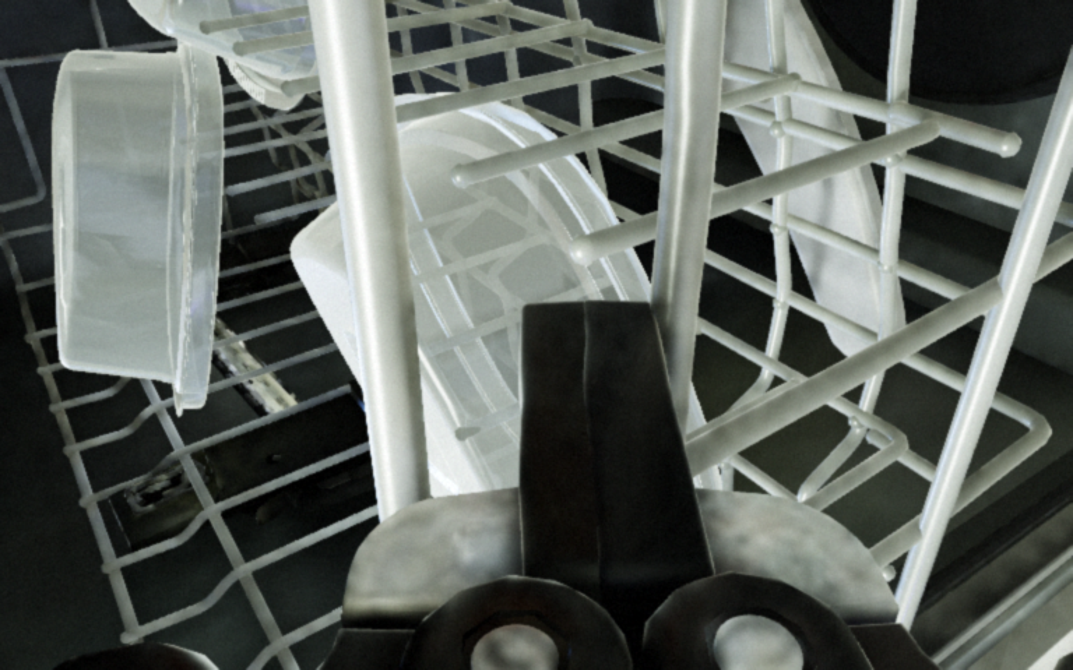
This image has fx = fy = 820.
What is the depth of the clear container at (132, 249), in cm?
36.1
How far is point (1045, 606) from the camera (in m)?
0.385
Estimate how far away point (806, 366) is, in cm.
50.5
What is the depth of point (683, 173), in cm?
7.0
